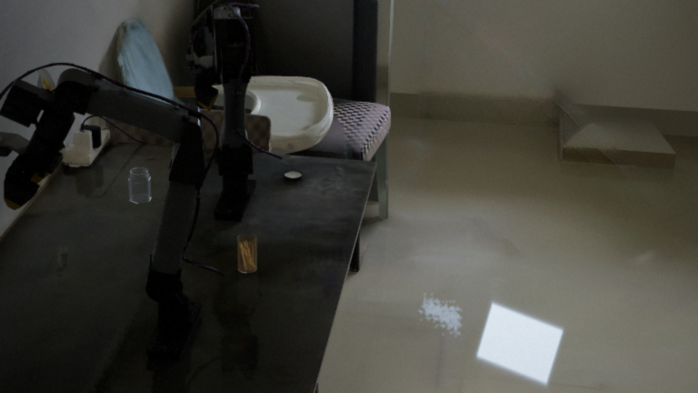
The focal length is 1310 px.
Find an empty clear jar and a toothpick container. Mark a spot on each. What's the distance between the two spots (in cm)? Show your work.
Empty clear jar: pixel (140, 174), depth ≈ 315.8 cm
Toothpick container: pixel (249, 253), depth ≈ 285.6 cm
Gap across the image ≈ 33.6 cm
Depth gap = 315.8 - 285.6 = 30.2 cm
Distance = √(gap across the image² + depth gap²) = √(33.6² + 30.2²) = 45.2 cm
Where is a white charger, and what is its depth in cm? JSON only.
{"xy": [84, 140], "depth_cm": 335.8}
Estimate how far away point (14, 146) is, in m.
2.43
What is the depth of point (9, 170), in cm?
239.1
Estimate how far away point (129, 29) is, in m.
3.84
